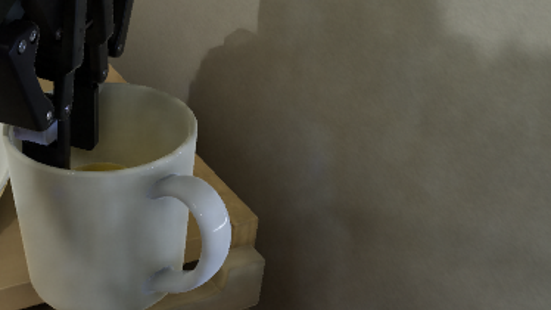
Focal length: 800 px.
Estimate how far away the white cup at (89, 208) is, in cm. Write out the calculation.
Real size: about 8.8 cm
Edge pixels: (20, 232), (192, 173)
Size in the image = sqrt((192 - 20)^2 + (232 - 173)^2) = 182 px
Distance from the camera = focal length * real size / size in the image = 800 * 8.8 / 182 = 38.7 cm
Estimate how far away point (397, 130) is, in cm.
55.7
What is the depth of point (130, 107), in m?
0.442
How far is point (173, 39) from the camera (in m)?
0.805
